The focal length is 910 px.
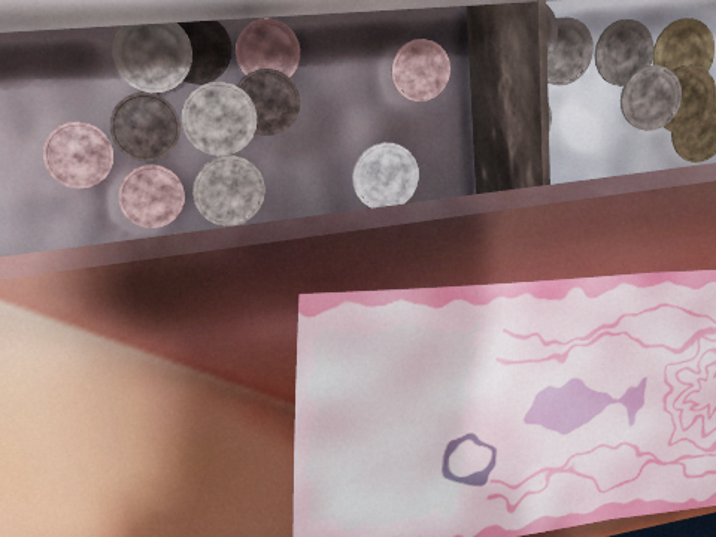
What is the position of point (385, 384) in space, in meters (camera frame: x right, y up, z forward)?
(0.006, -0.024, 0.191)

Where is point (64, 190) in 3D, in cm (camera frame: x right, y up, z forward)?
(-9.0, 2.4, 28.2)

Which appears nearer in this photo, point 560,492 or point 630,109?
point 560,492

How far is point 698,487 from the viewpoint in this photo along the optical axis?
0.226 m

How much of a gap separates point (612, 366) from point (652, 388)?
0.045ft

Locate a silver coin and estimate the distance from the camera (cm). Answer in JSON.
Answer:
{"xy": [224, 132], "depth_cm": 28.6}

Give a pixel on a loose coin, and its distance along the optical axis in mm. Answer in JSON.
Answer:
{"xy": [686, 44], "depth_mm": 325}

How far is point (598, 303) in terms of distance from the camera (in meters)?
0.200

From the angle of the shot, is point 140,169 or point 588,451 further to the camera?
point 140,169

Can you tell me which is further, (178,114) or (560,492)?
(178,114)

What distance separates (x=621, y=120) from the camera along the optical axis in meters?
0.330

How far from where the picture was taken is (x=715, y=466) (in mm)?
226

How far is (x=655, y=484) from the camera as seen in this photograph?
8.75 inches

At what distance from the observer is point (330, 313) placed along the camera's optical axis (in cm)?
18.2

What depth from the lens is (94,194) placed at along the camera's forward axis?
0.934 feet

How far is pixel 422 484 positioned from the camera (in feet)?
0.662

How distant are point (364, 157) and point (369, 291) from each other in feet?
0.422

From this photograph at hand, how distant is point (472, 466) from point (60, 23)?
5.63 inches
